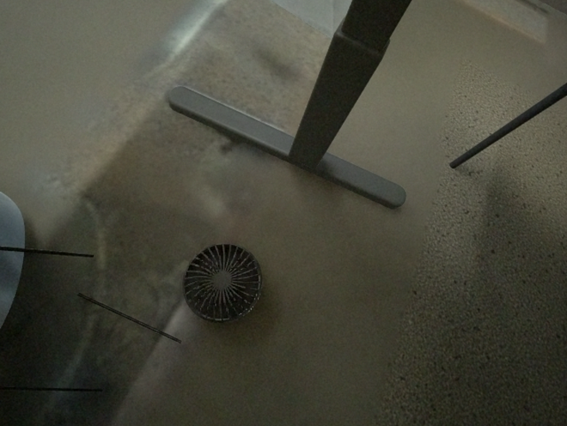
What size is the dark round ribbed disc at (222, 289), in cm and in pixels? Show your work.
Physical size ≈ 15.7 cm
Endpoints: (222, 242), (222, 322)
Size in the image = 322 − 242 = 80 px
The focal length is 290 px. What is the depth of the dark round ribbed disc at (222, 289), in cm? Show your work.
Distance = focal length × physical size ÷ size in the image = 290 × 15.7 ÷ 80 = 56.9 cm
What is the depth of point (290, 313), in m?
0.636
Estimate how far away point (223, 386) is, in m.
0.567
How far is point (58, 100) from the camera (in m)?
0.702
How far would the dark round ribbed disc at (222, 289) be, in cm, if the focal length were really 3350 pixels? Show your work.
Distance = focal length × physical size ÷ size in the image = 3350 × 15.7 ÷ 80 = 657.4 cm
